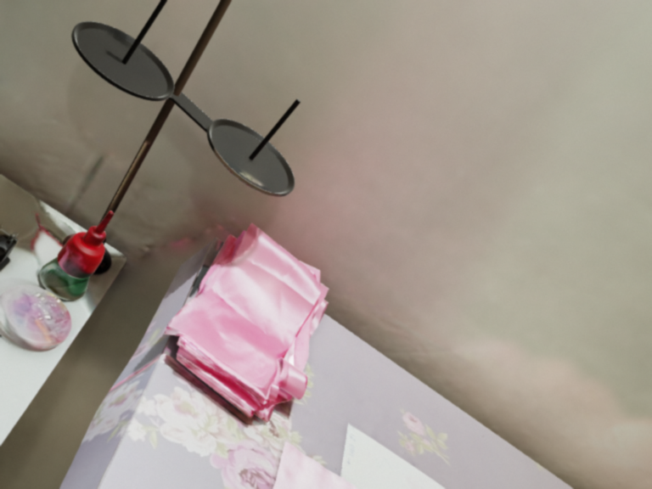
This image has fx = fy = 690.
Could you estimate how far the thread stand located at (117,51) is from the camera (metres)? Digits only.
0.808
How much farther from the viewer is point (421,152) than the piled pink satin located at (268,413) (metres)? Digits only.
0.163
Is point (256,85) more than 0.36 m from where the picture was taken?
Yes.
